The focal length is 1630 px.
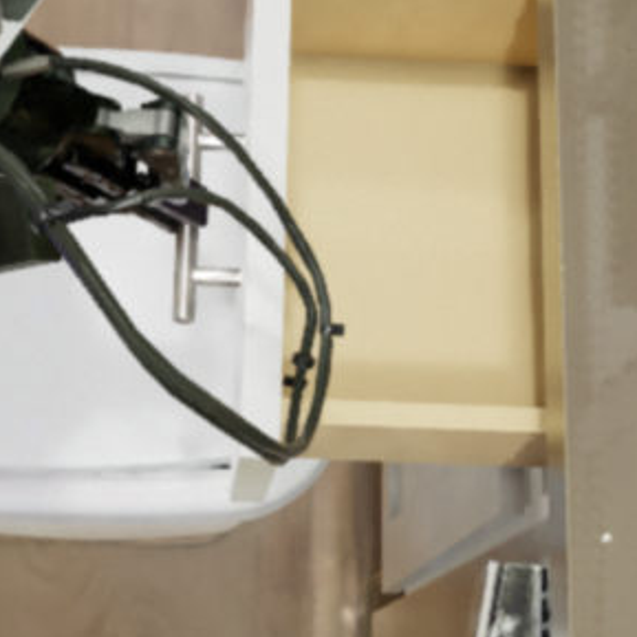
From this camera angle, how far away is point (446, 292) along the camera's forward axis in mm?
922

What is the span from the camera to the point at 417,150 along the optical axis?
941mm

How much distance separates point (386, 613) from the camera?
4.631 ft

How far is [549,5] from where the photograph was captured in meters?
0.791

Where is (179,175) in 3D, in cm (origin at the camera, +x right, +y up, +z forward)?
(-6.8, 7.0, 79.3)

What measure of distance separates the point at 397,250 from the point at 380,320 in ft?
0.139

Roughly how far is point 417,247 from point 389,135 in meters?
0.069

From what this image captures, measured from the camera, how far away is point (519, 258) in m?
0.930

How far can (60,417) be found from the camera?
1.036m

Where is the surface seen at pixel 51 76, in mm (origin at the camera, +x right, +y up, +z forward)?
(-123, 111, 743)

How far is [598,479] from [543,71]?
0.206 metres

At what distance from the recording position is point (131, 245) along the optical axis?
1061 mm

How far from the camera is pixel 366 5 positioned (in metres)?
0.880

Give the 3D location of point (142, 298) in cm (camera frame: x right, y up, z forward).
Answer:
(-11.4, 1.3, 105.4)

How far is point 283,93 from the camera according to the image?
0.806 meters
